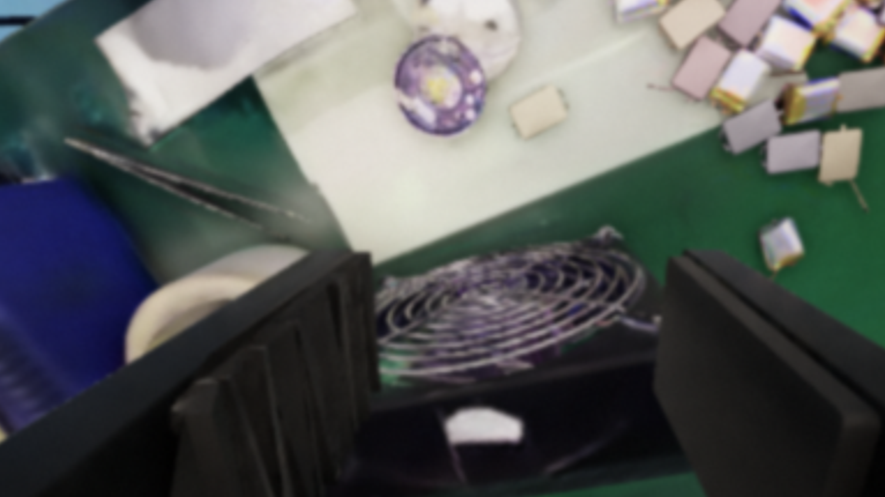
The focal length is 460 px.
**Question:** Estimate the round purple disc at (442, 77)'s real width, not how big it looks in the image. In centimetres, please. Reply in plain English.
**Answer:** The width of the round purple disc at (442, 77) is 4.3 centimetres.

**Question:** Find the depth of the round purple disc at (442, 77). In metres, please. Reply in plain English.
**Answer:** The distance from the camera to the round purple disc at (442, 77) is 0.206 metres.

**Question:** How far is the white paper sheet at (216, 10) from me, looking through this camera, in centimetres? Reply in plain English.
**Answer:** Relative to the camera, the white paper sheet at (216, 10) sits at a depth of 20.8 centimetres.

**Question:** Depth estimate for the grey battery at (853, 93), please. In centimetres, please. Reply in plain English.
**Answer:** From the lens, the grey battery at (853, 93) is about 20.9 centimetres away.

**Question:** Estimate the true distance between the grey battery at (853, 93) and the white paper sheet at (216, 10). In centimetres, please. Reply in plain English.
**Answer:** The Euclidean distance from the grey battery at (853, 93) to the white paper sheet at (216, 10) measures 29.3 centimetres.

